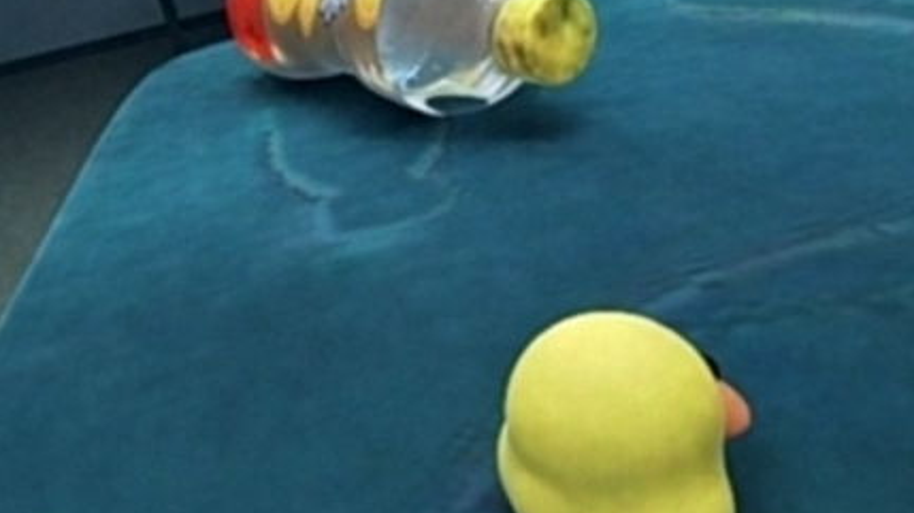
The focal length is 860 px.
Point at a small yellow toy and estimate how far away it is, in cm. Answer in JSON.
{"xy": [627, 441], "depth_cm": 10.6}
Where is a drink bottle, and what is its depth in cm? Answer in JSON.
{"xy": [348, 9], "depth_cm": 31.8}
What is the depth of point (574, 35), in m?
0.269
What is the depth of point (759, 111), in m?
0.263
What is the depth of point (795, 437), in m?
0.138
